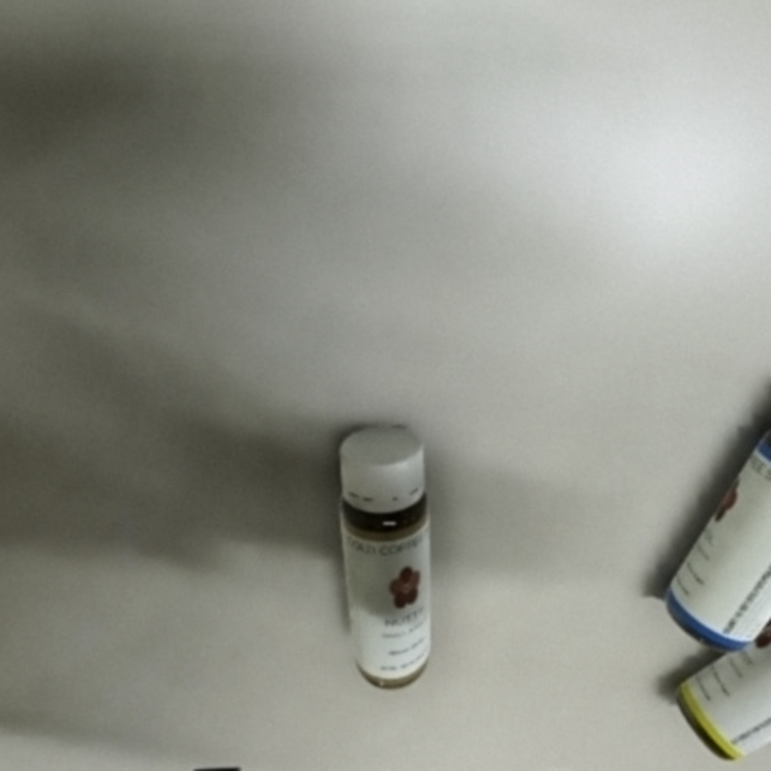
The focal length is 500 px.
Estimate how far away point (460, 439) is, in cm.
14.1
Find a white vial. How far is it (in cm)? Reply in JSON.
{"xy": [391, 566], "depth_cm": 12.9}
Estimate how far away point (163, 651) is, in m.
0.174
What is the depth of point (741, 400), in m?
0.136
